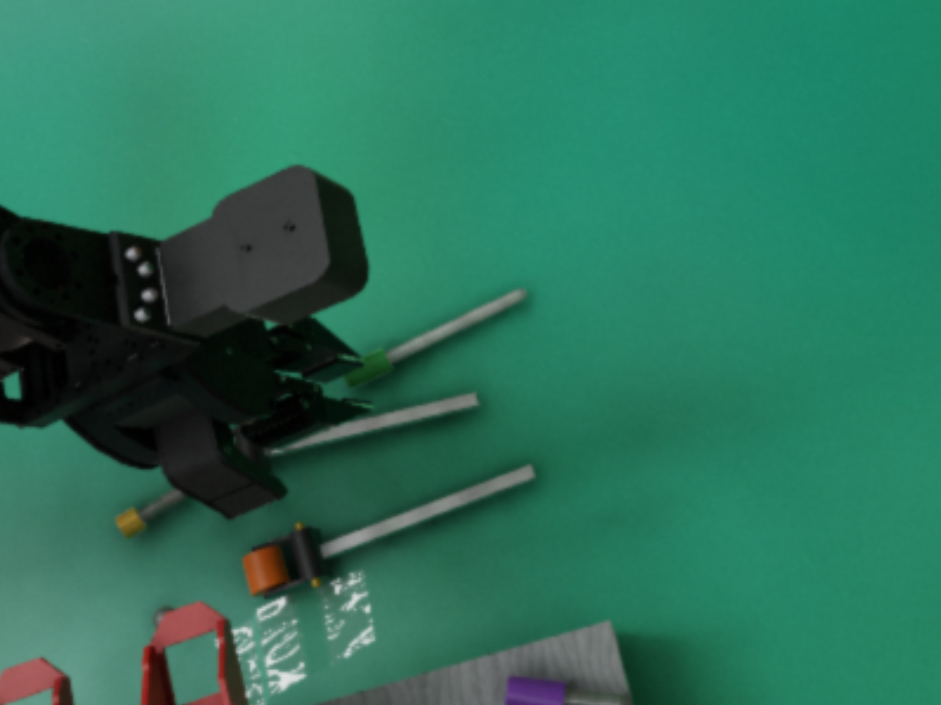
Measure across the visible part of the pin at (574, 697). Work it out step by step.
Physical size ≈ 5.7 cm
Endpoints: (507, 690), (624, 703)
Apparent size = √((624 − 507)² + (703 − 690)²) = 118 px
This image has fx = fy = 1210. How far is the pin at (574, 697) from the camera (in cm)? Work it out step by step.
Distance from the camera = focal length × physical size / apparent size = 1210 × 5.7 / 118 = 58.4 cm
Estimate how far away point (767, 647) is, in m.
0.676
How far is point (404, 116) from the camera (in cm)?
80.3
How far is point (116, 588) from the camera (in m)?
0.700
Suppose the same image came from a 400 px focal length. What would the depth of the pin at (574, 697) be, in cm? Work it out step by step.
Distance from the camera = focal length × physical size / apparent size = 400 × 5.7 / 118 = 19.3 cm
